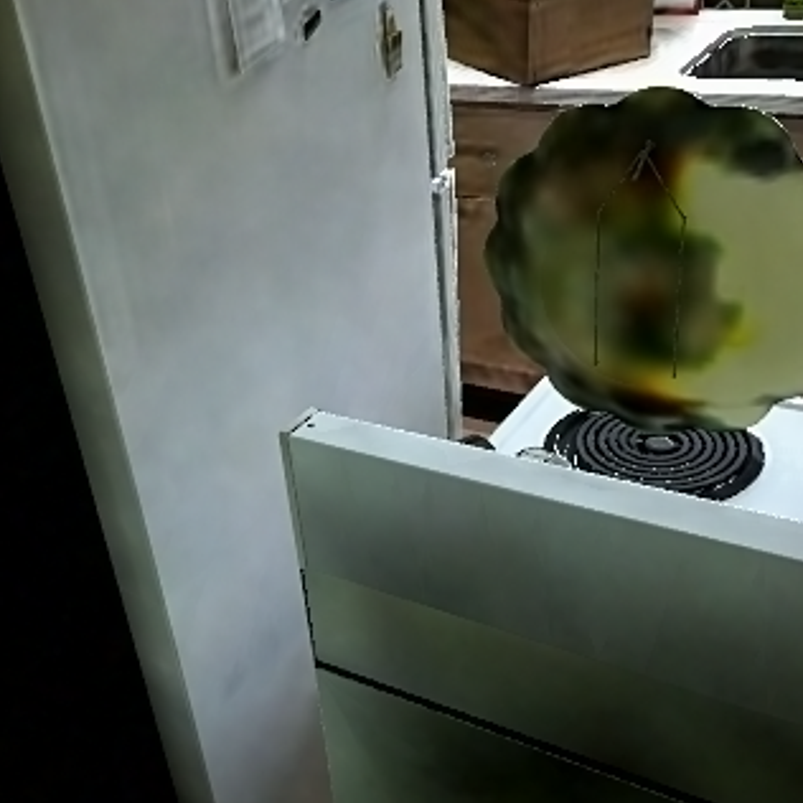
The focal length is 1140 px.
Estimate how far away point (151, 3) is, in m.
1.092
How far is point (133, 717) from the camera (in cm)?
150.8
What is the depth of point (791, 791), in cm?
90.5
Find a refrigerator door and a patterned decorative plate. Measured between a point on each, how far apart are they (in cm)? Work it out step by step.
Refrigerator door: pixel (443, 263), depth ~ 169.0 cm
Patterned decorative plate: pixel (728, 212), depth ~ 62.0 cm
Gap in the image plane ~ 18.2 cm
Depth gap = 169.0 - 62.0 = 107.0 cm
Total distance = sqrt(gap in the image plane**2 + depth gap**2) = sqrt(18.2**2 + 107.0**2) = 108.5 cm
